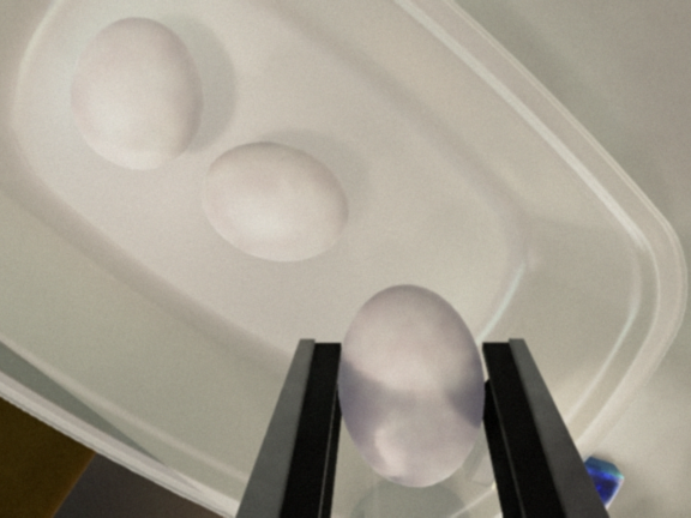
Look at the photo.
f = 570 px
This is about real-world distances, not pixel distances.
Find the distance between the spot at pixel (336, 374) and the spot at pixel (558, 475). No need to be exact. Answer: about 6 cm
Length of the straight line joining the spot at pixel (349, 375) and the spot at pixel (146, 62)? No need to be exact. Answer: about 12 cm
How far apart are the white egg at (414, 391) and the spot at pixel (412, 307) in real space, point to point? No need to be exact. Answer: about 2 cm
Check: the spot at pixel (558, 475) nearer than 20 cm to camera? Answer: yes
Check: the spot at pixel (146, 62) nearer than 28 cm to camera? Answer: yes
